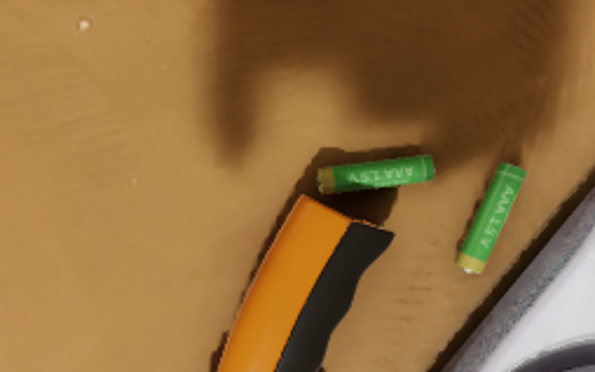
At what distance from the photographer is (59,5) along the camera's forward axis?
0.168 meters

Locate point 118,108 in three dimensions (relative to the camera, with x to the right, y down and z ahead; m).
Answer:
(-0.074, -0.031, 0.172)

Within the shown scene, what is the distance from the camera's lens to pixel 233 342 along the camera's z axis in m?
0.152

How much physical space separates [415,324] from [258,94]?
0.376ft

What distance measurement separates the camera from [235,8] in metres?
0.171

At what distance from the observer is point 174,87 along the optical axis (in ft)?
0.565

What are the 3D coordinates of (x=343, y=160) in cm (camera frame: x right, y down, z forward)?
(1.7, -1.0, 17.6)

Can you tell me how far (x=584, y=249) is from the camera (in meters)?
0.159

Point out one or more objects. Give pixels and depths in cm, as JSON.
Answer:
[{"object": "green battery", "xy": [394, 171], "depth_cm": 16.7}, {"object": "orange infrared thermometer", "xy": [324, 251], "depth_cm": 14.9}]

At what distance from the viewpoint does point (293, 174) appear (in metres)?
0.176

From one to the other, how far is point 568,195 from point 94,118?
0.193 meters

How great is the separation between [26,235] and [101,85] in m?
0.070

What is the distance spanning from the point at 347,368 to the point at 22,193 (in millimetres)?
154

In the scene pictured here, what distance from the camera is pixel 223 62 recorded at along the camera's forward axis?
0.565ft

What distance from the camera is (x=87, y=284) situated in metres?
0.175
